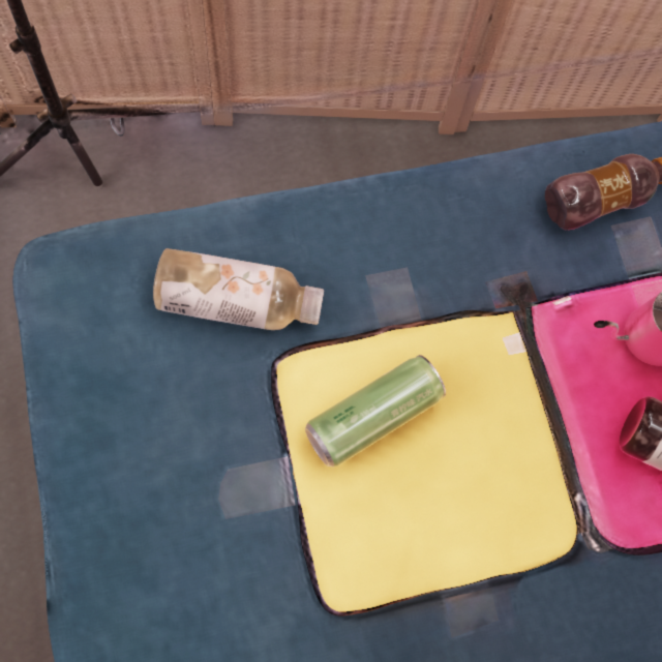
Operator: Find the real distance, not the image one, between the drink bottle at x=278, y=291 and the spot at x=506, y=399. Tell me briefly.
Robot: Around 28.1 cm, point to point.
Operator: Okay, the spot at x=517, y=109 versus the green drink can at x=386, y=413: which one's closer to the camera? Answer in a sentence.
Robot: The green drink can at x=386, y=413 is closest.
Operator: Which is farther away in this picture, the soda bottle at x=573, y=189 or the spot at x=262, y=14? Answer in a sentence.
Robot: That's the spot at x=262, y=14.
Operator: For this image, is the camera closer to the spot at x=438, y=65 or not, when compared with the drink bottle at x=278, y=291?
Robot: no
